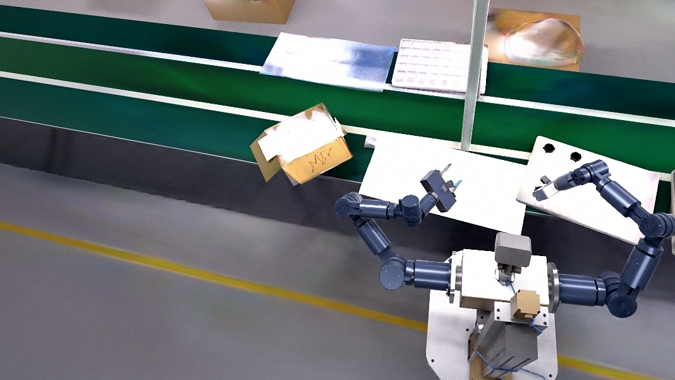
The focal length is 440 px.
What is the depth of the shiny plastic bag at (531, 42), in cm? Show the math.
True size ≈ 43.6 cm
Edge pixels: (503, 42), (582, 42)
Apparent size = 582 - 503 = 79 px
Distance = focal length × true size / apparent size = 440 × 43.6 / 79 = 242.8 cm
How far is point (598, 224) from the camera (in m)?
1.821
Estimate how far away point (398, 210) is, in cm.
166.9
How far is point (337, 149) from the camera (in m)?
1.954
